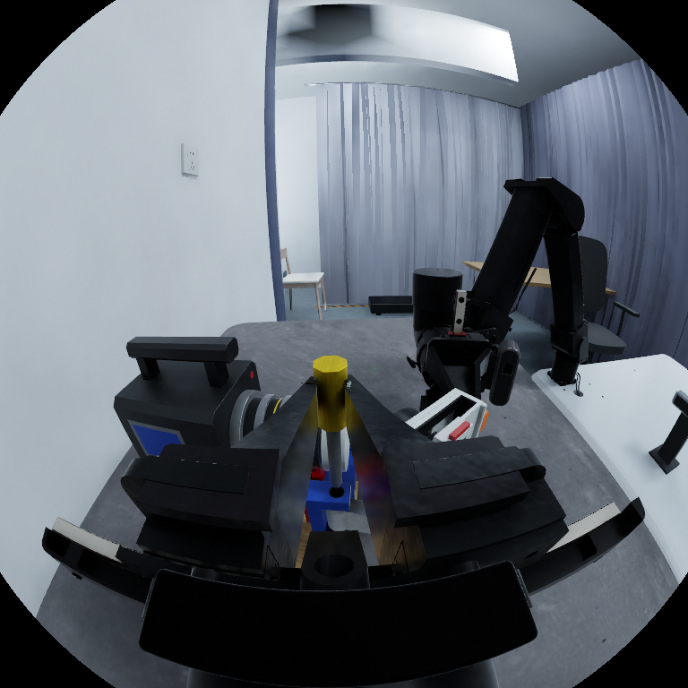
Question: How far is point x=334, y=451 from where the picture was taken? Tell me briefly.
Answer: It's about 0.134 m away.

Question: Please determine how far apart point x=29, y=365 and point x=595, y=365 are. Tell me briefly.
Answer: Close to 1.102 m.

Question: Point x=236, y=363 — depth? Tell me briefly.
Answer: Approximately 0.219 m.

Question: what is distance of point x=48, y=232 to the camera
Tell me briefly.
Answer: Approximately 0.215 m.

